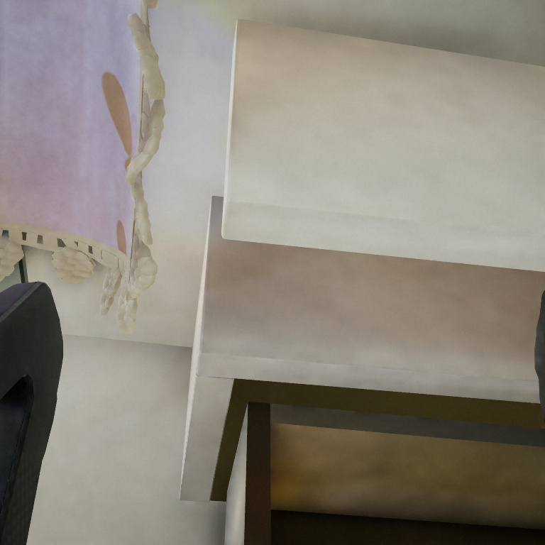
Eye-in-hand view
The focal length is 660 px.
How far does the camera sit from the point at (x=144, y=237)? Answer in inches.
9.1 inches from the camera.
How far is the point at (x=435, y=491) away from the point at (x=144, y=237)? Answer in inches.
About 7.7 inches, straight-line.
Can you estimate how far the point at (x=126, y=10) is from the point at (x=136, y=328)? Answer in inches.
Around 8.2 inches, point to point.
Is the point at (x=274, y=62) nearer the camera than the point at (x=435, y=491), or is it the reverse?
The point at (x=274, y=62).
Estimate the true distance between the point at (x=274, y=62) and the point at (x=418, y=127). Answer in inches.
About 2.4 inches apart.
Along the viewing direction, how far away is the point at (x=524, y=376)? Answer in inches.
Approximately 10.9 inches.
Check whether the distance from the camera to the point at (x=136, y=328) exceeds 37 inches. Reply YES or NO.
NO
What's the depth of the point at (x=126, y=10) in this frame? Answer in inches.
About 9.6 inches.
